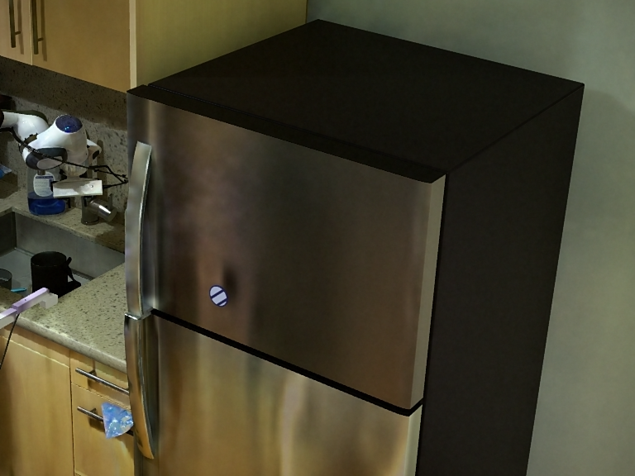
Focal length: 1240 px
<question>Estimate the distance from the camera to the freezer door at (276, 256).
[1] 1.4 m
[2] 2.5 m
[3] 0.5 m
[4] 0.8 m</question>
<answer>[2]</answer>
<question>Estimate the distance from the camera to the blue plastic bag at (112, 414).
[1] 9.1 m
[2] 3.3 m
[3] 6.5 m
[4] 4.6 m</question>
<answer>[2]</answer>
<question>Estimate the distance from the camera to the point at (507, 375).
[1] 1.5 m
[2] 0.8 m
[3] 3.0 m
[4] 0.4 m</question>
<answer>[3]</answer>
